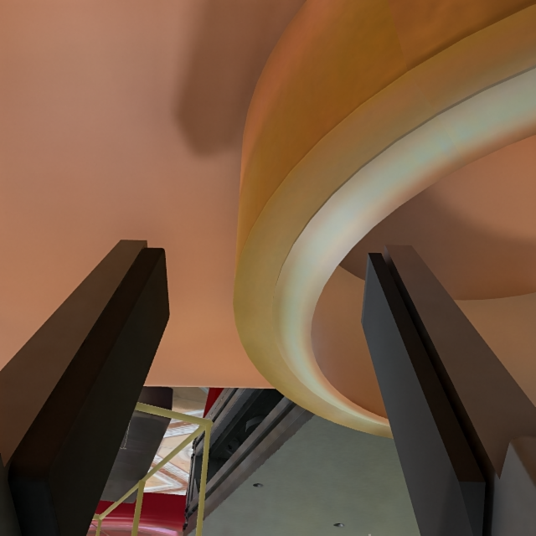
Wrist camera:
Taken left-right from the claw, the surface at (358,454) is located 7 cm right.
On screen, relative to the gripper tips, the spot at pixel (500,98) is higher.
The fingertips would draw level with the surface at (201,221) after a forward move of 2 cm.
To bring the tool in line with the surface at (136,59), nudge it left.
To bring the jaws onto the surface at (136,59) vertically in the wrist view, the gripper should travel 3 cm up.
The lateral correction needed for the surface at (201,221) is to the left.
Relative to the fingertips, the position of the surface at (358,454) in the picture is lower.
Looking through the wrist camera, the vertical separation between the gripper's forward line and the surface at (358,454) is 27 cm down.
